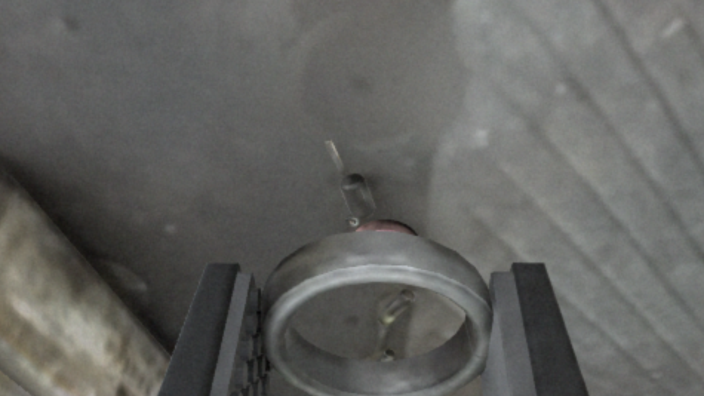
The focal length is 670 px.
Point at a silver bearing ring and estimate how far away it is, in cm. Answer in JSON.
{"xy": [449, 362], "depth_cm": 10.1}
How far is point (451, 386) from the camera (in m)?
0.101
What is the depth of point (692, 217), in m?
0.181
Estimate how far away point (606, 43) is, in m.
0.147
